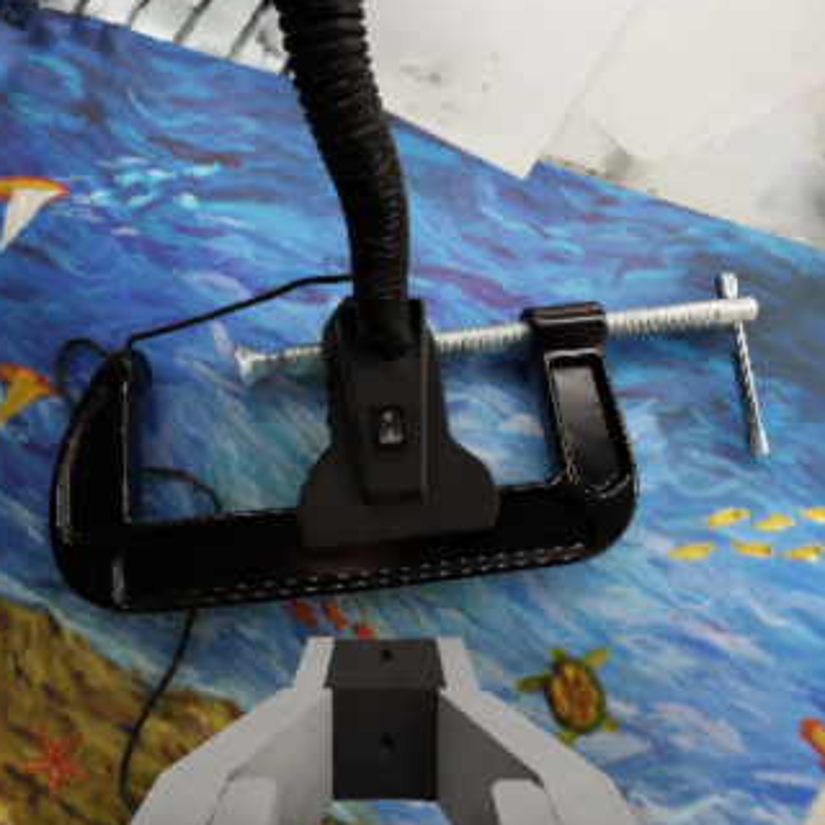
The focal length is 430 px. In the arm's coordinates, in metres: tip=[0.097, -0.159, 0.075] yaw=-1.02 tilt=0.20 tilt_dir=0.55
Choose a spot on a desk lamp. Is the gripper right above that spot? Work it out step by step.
Desk lamp: at (398, 485)
Going straight down, the gripper lands at: (386, 564)
Offset right in the picture ≈ 0.006 m
Offset up in the picture ≈ 0.038 m
Picture right, in the arm's axes = (cos(yaw), sin(yaw)) = (cos(-1.02), sin(-1.02)) = (0.523, -0.852)
Picture up, in the arm's axes = (-sin(yaw), cos(yaw)) = (0.852, 0.523)
Move = offset right * picture right + offset up * picture up = 0.006 * (0.523, -0.852) + 0.038 * (0.852, 0.523) = (0.036, 0.015) m
Goal = tip + move = (0.097, -0.159) + (0.036, 0.015) = (0.133, -0.144) m
Distance to move = sqrt(0.036^2 + 0.015^2) = 0.039 m
Lined up (within 0.02 m)? 0.039 >= 0.02, so no
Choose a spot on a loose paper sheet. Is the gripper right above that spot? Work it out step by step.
Loose paper sheet: at (748, 112)
Going straight down, the gripper lands at: (386, 564)
Offset right in the picture ≈ 0.236 m
Offset up in the picture ≈ 0.279 m
Picture right, in the arm's axes = (cos(yaw), sin(yaw)) = (cos(-1.02), sin(-1.02)) = (0.523, -0.852)
Picture up, in the arm's axes = (-sin(yaw), cos(yaw)) = (0.852, 0.523)
Move = offset right * picture right + offset up * picture up = 0.236 * (0.523, -0.852) + 0.279 * (0.852, 0.523) = (0.361, -0.055) m
Goal = tip + move = (0.097, -0.159) + (0.361, -0.055) = (0.458, -0.214) m
Distance to move = sqrt(0.361^2 + (-0.055)^2) = 0.365 m
Lined up (within 0.02 m)? 0.365 >= 0.02, so no
